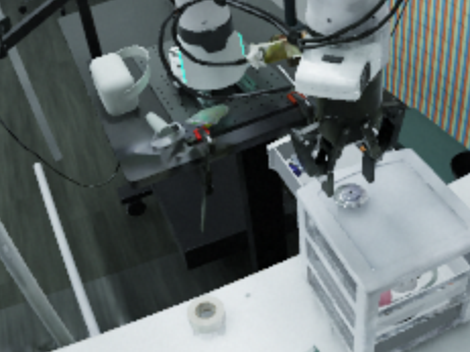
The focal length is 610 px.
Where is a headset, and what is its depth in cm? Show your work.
Location: (114, 92)
Edge pixels: (97, 90), (150, 71)
Size in the image = √((150 − 97)² + (90 − 71)²) = 56 px
True size ≈ 12.7 cm
Depth = focal length × true size / size in the image = 610 × 12.7 / 56 = 138.3 cm
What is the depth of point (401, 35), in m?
2.194
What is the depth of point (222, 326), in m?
0.828
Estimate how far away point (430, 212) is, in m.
0.719
